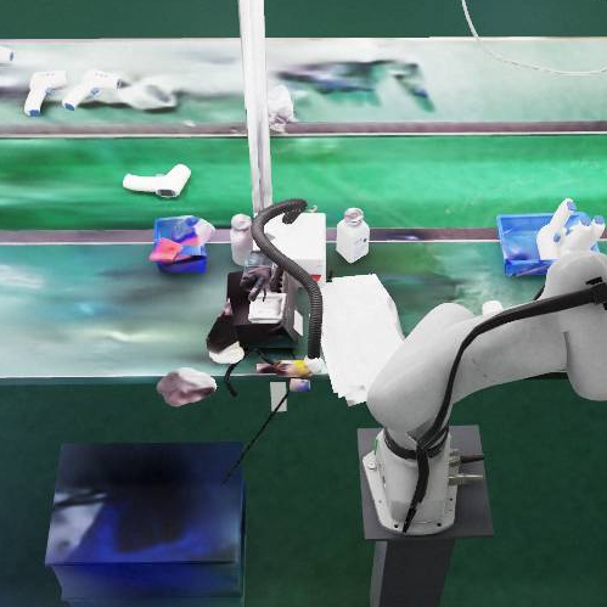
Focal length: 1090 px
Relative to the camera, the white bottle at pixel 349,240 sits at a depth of 2.34m.
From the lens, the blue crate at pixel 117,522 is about 2.41m away.
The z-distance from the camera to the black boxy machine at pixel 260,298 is 2.22m.
